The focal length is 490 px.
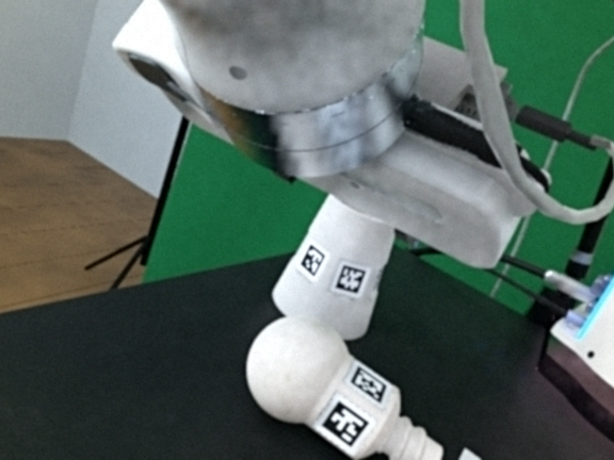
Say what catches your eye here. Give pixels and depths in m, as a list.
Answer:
- white light bulb [320, 391]: 0.252 m

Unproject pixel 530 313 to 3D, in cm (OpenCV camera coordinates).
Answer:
(27.7, 10.4, 58.9)

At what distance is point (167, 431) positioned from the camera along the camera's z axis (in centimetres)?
24.3

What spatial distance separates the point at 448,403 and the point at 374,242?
0.13 meters

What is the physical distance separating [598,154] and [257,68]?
0.89m

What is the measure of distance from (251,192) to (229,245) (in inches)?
6.20

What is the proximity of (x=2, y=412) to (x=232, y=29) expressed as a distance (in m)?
0.20

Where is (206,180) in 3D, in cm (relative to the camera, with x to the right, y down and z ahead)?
(-25.8, -12.7, 125.9)

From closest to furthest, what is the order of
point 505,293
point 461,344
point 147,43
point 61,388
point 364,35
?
point 364,35 < point 147,43 < point 61,388 < point 461,344 < point 505,293

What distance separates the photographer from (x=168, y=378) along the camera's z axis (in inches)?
10.91

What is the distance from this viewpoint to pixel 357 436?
25.4 centimetres

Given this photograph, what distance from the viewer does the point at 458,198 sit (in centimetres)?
18.5

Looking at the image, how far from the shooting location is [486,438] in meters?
0.33

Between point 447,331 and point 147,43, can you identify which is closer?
point 147,43

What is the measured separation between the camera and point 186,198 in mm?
1288

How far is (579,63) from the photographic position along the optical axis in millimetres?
848

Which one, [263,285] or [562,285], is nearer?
[263,285]

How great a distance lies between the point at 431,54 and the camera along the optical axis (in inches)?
9.55
